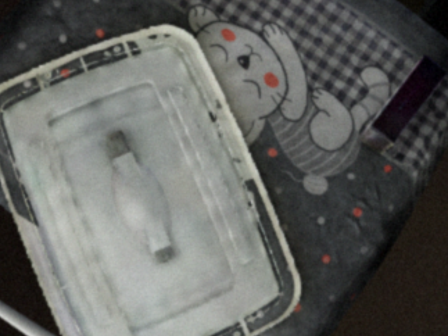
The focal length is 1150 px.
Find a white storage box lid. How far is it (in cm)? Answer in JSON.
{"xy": [138, 185], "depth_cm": 135.3}
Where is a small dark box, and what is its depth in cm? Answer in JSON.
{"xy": [427, 82], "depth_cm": 140.2}
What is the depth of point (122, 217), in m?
1.346
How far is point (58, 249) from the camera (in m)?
1.322
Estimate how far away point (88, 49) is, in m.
1.390
